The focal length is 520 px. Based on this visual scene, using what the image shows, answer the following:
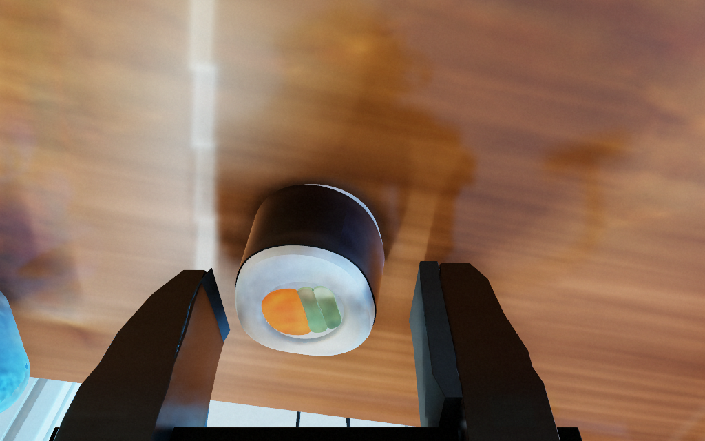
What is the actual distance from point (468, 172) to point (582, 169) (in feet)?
0.089

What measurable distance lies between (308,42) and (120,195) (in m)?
0.061

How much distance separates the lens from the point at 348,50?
108 mm

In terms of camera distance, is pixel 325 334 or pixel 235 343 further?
pixel 235 343

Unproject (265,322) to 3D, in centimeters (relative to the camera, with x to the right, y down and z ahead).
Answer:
(-2.0, 2.3, 11.8)

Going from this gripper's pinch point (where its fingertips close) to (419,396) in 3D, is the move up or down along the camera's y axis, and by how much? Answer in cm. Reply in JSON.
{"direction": "down", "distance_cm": 2.2}

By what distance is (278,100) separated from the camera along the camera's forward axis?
11.5cm

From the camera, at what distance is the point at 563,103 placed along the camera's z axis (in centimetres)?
11.5

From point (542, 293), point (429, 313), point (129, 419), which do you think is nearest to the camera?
point (129, 419)

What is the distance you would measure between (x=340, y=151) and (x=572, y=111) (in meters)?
0.053

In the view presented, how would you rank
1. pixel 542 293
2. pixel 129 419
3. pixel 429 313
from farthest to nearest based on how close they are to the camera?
pixel 542 293
pixel 429 313
pixel 129 419

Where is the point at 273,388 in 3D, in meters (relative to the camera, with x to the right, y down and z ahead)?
(-0.026, 0.056, 0.175)

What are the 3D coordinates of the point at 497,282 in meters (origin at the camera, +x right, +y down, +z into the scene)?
(0.041, 0.017, 0.147)

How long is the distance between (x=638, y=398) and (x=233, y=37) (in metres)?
0.172

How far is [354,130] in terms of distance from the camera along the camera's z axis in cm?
11.9

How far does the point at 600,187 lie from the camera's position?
128mm

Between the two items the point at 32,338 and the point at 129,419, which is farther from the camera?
the point at 32,338

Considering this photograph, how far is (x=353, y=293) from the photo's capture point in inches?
4.40

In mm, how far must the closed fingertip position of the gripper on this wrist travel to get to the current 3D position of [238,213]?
28

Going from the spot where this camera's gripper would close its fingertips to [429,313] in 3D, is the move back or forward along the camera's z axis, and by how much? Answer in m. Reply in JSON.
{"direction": "back", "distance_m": 0.020}

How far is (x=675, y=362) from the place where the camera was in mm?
167

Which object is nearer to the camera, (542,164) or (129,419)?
(129,419)

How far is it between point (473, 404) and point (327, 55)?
7.4cm

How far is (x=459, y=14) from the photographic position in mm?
104

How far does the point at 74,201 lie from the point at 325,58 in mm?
73

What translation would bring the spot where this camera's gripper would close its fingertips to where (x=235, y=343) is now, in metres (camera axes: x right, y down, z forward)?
(-0.027, 0.020, 0.030)

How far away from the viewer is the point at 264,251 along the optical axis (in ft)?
0.357
